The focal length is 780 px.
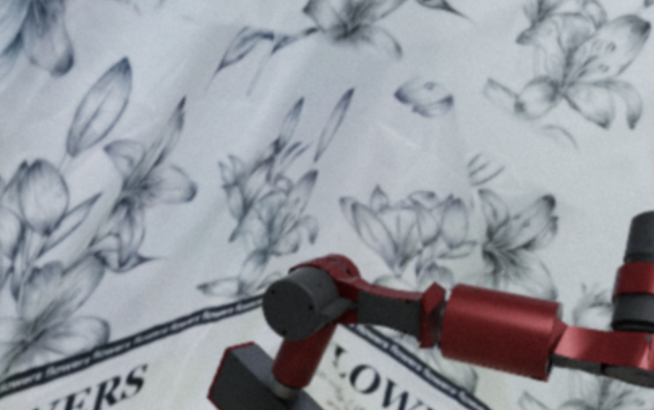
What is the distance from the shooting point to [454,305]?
0.677m

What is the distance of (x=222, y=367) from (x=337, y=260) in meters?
0.207

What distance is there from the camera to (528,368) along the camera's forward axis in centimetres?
65.1

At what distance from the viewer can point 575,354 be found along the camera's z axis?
64.3 cm

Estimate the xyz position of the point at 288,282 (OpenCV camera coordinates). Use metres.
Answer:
(-0.034, 0.071, 0.710)

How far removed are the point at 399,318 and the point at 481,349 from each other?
0.088 metres

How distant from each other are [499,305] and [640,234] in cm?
13.7

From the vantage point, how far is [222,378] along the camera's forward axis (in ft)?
2.896

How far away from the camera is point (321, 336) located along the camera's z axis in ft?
2.615

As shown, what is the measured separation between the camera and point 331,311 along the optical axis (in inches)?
27.79

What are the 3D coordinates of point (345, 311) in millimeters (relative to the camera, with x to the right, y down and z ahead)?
(18, 102, 742)

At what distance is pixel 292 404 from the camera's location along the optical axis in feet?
2.720

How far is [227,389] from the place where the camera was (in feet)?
2.881

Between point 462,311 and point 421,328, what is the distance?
4.9 cm

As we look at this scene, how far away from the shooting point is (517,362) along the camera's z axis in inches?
25.69

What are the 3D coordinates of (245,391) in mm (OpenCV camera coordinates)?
(-90, 205, 859)

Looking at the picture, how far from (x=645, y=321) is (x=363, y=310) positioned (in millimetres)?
251

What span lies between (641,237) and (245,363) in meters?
0.441
